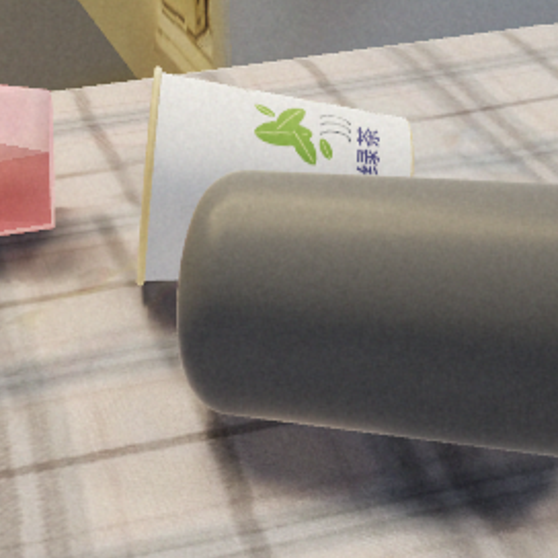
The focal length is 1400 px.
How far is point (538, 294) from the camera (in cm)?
34.1
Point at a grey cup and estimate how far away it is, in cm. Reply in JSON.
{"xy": [427, 286], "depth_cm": 34.9}
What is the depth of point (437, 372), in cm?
35.0
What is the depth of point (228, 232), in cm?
36.7
